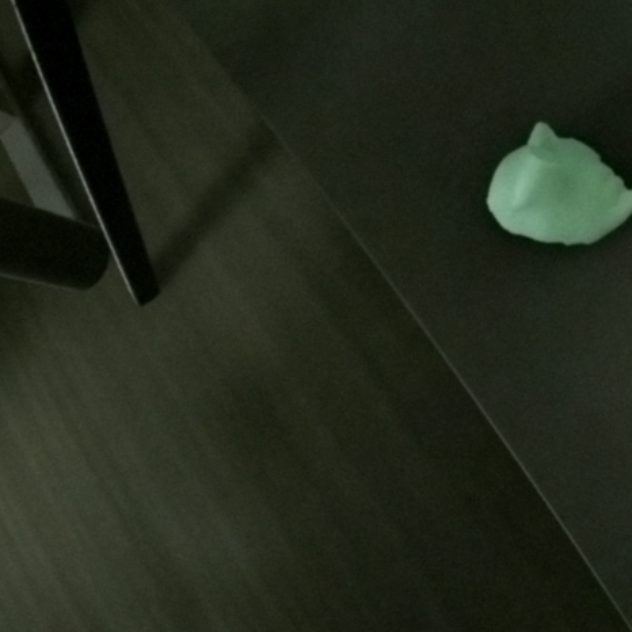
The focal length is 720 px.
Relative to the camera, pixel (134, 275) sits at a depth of 107.6 centimetres.
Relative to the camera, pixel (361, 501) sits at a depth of 100.1 centimetres.
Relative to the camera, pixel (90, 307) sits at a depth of 121.8 centimetres.
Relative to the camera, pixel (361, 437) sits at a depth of 101.2 centimetres.
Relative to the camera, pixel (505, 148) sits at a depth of 22.6 centimetres.
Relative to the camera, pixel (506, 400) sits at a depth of 21.7 centimetres.
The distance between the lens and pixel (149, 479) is 113.4 centimetres.
